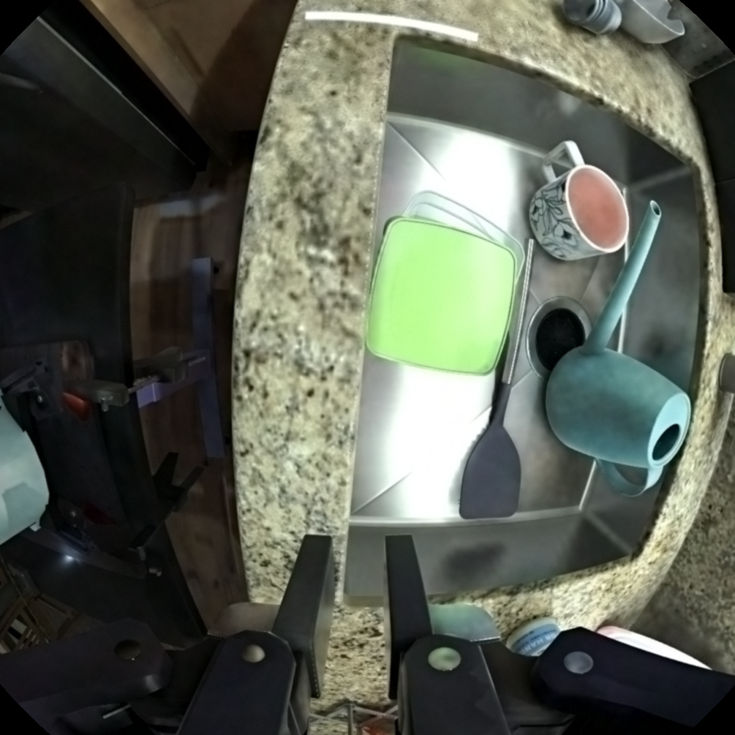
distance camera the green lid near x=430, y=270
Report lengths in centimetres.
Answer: Depth: 23.1 centimeters.
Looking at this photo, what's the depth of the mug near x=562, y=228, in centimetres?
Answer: About 29.2 centimeters from the camera.
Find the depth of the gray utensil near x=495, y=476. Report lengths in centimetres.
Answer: I'd say 39.2 centimeters.
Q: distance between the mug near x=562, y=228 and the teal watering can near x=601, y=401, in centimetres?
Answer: Straight line: 18.9 centimeters.
